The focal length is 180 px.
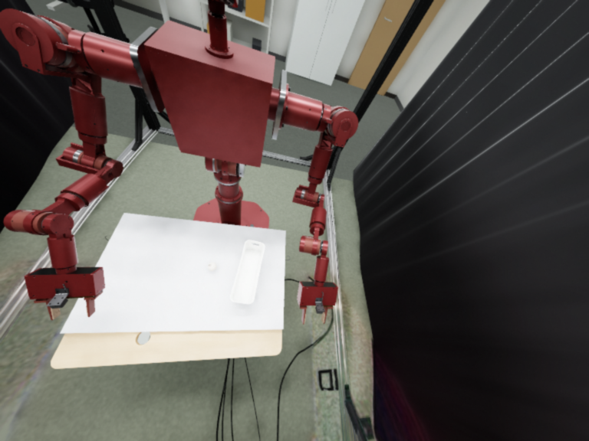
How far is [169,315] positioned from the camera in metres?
0.734

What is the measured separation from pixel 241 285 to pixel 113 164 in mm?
684

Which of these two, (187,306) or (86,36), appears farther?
(187,306)

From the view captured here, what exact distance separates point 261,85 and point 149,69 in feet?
0.954

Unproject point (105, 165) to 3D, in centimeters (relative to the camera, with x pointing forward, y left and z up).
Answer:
(64.5, 67.9, 19.7)

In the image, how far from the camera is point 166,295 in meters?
0.763

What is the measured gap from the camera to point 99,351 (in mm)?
648

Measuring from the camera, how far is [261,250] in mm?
931

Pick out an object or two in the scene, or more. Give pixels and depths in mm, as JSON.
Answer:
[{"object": "long white bin", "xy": [249, 278], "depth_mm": 880}]

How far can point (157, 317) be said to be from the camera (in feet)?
2.364

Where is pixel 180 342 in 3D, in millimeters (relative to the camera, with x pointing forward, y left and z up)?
(719, 456, -490)

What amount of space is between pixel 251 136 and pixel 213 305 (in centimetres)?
71.2

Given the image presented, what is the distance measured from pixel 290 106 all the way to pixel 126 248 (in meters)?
0.916

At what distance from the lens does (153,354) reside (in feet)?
2.239

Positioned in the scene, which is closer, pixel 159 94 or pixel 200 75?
pixel 200 75

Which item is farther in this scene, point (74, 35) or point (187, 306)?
point (187, 306)

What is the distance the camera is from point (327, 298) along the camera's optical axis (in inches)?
26.42

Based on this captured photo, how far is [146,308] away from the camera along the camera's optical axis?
0.724 metres
